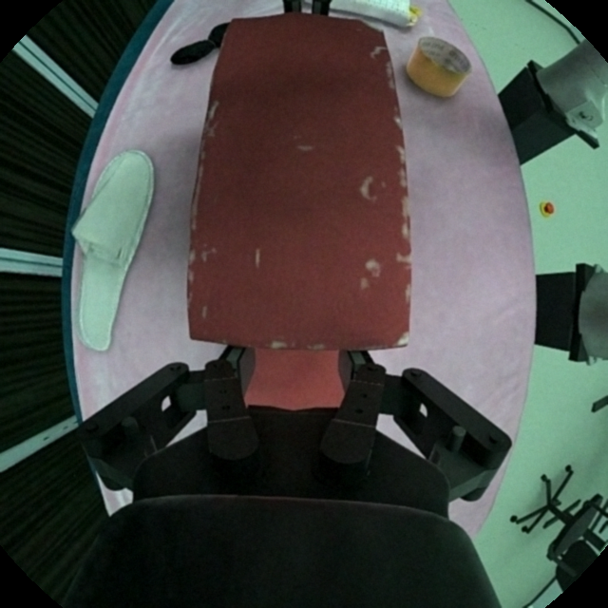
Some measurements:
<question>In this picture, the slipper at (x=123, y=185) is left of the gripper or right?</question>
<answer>Left</answer>
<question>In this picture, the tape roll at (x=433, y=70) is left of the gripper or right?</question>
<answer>Right</answer>
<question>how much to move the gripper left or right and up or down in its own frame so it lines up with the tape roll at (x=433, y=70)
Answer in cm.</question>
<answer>18.4 cm to the right; 32.0 cm up</answer>
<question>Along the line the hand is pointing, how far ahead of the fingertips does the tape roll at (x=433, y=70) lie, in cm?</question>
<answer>16.6 cm</answer>
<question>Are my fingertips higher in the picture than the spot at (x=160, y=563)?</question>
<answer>Yes</answer>
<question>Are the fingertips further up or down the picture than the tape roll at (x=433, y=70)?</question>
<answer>Down</answer>
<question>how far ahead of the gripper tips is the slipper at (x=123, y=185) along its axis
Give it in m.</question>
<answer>0.152 m</answer>
